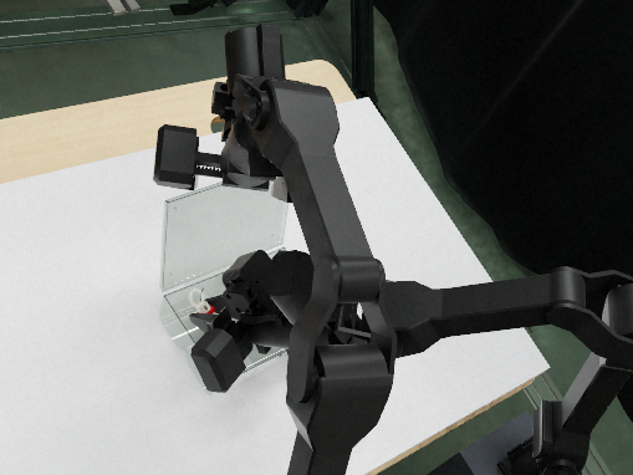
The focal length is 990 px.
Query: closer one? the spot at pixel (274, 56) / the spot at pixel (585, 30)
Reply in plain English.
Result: The spot at pixel (274, 56) is nearer the lens.
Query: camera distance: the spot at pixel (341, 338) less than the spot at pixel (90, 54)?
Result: yes
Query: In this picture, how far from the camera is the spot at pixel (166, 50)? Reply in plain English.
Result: I'd estimate 7.4 ft.
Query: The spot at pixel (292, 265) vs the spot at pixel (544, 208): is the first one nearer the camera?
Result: yes
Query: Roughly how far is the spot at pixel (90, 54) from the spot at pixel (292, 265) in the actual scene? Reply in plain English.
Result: Roughly 4.4 ft.
